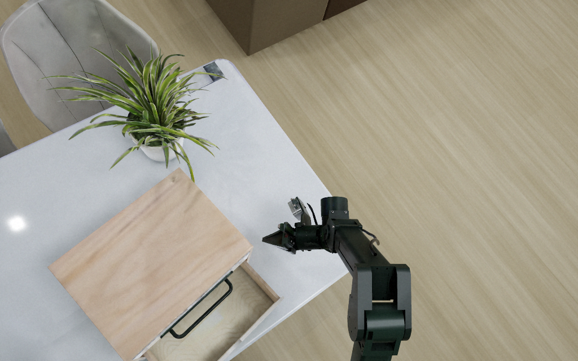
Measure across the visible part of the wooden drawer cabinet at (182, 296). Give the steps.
Actual size ≈ 43.5 cm
Endpoints: (116, 214), (229, 354)
Size in the image = √((229 - 116)² + (354 - 214)²) = 180 px
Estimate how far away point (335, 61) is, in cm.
236.7
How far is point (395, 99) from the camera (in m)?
2.334
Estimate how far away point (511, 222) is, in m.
2.161
